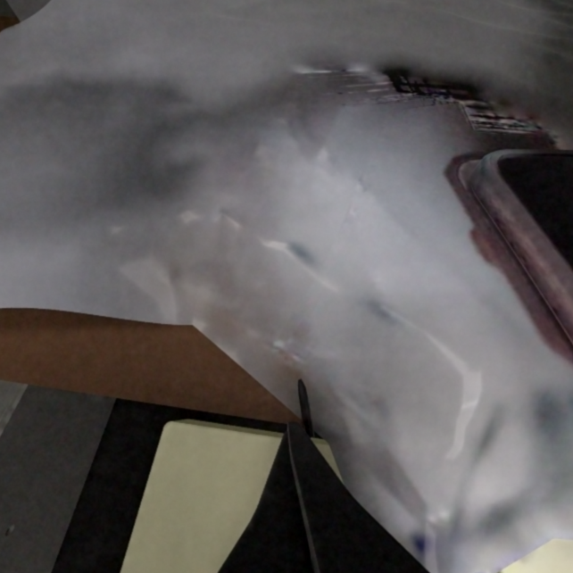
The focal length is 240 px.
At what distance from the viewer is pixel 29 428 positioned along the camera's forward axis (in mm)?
286

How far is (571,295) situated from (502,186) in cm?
3.9

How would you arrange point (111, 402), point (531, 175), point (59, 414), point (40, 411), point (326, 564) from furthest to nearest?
point (111, 402), point (59, 414), point (40, 411), point (531, 175), point (326, 564)

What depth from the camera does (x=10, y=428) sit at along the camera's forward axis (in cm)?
26.4

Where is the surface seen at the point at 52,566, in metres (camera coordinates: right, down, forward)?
(-0.327, 0.381, 0.350)

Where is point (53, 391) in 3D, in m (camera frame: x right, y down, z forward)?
(-0.303, 0.131, 0.310)

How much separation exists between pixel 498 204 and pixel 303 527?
0.105 metres

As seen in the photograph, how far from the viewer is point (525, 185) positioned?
0.085 meters

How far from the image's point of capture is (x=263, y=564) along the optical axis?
0.030 metres

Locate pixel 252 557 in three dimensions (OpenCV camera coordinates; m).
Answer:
(-0.004, 0.031, 0.031)

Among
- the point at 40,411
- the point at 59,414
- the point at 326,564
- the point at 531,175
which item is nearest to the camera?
the point at 326,564

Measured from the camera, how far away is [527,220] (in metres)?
0.078

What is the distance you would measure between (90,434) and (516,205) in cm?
55.6

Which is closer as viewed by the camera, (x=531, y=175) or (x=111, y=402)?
(x=531, y=175)

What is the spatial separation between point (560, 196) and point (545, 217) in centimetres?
1.3

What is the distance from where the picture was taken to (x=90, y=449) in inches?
15.49

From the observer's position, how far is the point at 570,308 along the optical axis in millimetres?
70

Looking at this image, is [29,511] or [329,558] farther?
[29,511]

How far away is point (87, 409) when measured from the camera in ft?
1.225

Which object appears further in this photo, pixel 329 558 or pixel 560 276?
pixel 560 276

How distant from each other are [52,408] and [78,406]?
0.048m

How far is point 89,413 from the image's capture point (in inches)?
14.98

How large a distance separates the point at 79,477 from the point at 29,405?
7.04 inches
